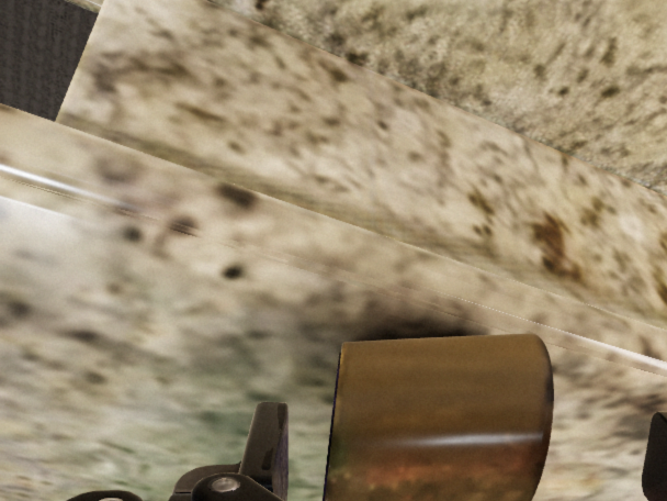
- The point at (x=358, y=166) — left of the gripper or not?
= Yes
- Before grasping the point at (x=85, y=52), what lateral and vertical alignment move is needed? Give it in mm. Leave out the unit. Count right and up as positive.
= -104, 94
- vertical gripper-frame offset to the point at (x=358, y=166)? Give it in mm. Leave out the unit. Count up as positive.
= 61
